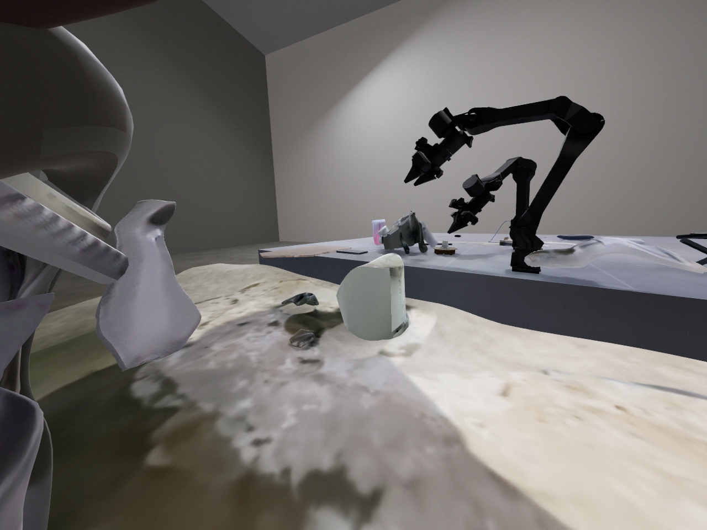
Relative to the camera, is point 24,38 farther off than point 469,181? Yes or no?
no

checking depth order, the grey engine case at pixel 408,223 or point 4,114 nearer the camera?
Point 4,114, I think.

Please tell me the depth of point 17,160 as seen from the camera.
10.9 centimetres from the camera.

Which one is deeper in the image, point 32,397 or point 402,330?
Point 402,330.

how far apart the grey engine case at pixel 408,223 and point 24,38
Somewhere around 90.9 centimetres.

